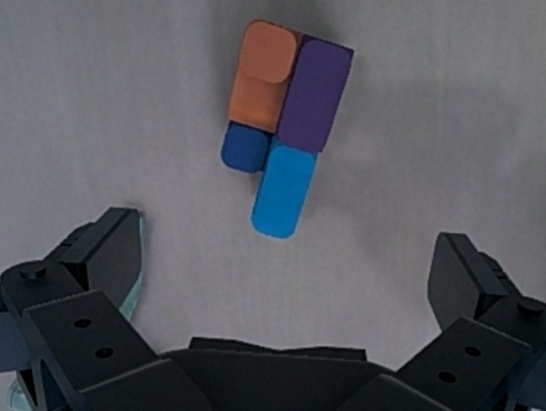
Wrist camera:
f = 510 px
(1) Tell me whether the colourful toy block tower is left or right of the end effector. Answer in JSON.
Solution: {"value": "left"}
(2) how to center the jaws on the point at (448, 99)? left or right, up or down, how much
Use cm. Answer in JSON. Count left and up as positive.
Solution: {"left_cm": -11.1, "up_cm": 0.3}
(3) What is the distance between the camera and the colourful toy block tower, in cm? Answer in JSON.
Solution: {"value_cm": 31.4}
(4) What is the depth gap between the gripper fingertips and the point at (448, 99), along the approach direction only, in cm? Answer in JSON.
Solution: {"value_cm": 25.1}
